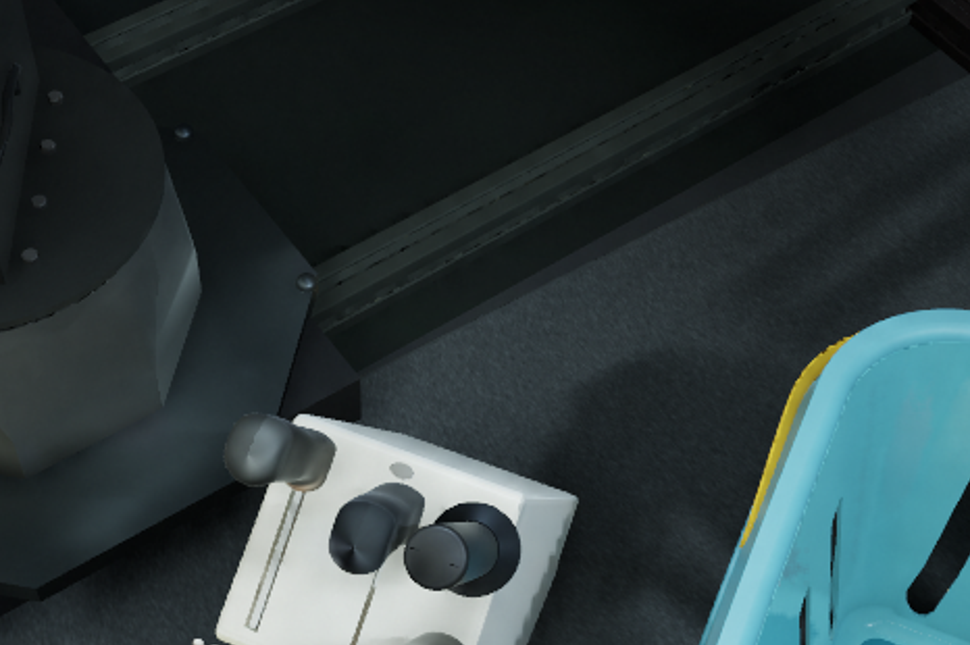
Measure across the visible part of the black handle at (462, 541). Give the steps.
Real span ≈ 2.4 cm
Edge pixels: (462, 504), (462, 596)
Span in the image = 596 - 504 = 92 px
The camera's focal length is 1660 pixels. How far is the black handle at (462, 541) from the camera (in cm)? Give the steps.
Depth = focal length * real span / span in the image = 1660 * 2.4 / 92 = 43.3 cm
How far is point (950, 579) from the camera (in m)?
0.584
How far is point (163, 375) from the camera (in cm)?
56.3
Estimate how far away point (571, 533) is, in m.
0.592
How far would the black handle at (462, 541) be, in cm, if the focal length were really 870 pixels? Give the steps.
Depth = focal length * real span / span in the image = 870 * 2.4 / 92 = 22.7 cm
